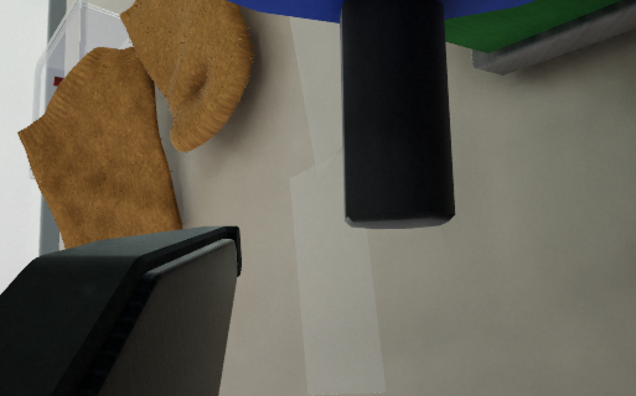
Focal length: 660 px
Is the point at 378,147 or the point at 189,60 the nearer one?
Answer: point at 378,147
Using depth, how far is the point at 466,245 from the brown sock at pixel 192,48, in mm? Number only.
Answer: 178
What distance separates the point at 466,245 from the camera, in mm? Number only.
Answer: 179
